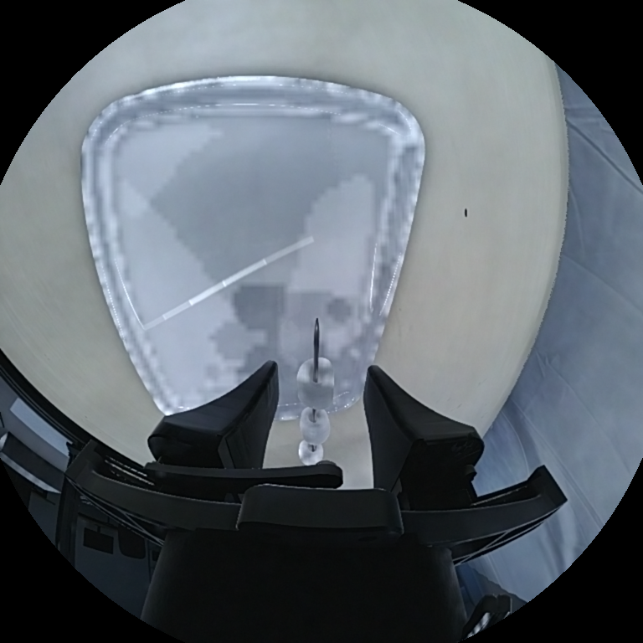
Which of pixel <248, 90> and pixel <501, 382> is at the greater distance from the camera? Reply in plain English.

Pixel <501, 382>, by depth.

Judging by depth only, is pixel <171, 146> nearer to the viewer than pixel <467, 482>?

No

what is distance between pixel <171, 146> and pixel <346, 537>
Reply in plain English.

Around 15.1 cm.

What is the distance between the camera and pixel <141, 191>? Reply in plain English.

Approximately 8.9 cm.

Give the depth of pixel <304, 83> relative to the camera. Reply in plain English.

Estimated at 7.3 cm.

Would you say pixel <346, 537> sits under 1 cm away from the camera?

No

